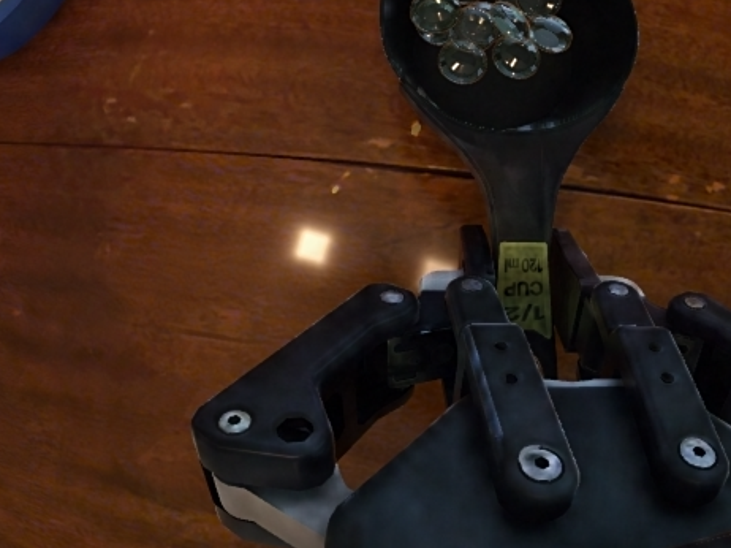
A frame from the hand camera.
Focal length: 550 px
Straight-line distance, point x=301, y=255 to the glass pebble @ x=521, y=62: eleven centimetres.
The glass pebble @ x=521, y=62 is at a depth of eighteen centimetres.
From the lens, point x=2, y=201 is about twenty-three centimetres away.
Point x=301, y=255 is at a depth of twenty-one centimetres.
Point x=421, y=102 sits fifteen centimetres from the camera.
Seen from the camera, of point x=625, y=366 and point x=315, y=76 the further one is point x=315, y=76.
